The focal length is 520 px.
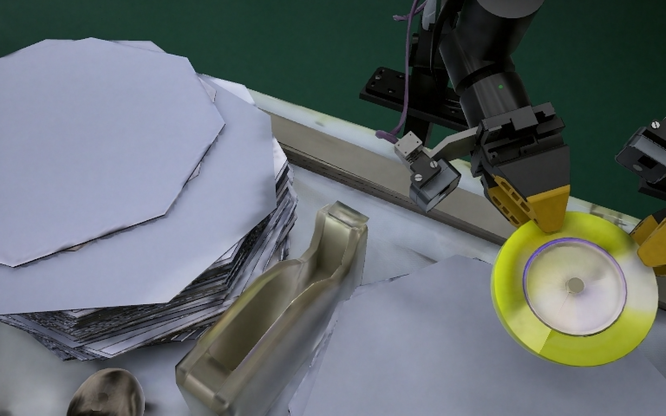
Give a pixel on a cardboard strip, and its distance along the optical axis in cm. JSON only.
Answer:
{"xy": [377, 191], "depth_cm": 73.9}

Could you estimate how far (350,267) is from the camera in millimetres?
584

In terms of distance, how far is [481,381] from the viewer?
0.516m

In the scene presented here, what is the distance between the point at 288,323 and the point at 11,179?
0.346 meters

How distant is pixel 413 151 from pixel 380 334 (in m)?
0.205

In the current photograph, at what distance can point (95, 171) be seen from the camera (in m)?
0.581

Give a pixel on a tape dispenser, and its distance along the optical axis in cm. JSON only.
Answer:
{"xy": [268, 360], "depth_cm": 48.0}

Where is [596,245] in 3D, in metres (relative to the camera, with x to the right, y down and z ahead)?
(0.213, 0.031, 0.424)

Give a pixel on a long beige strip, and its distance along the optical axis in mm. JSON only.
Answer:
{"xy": [341, 159], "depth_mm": 756}

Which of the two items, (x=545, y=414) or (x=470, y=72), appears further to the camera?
(x=545, y=414)

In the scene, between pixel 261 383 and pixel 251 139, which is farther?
pixel 251 139

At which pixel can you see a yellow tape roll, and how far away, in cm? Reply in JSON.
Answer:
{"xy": [577, 273], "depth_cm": 42.7}

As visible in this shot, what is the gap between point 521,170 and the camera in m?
0.421

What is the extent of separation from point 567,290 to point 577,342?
0.134 ft

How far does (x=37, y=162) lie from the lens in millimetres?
586

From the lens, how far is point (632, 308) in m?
0.408

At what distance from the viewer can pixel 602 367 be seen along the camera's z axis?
0.532m

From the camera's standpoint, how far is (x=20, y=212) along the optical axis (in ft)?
1.772

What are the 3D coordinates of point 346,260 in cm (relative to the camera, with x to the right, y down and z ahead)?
(1.5, 5.8, 58.0)

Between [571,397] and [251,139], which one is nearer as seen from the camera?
[571,397]

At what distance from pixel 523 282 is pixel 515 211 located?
0.070 metres
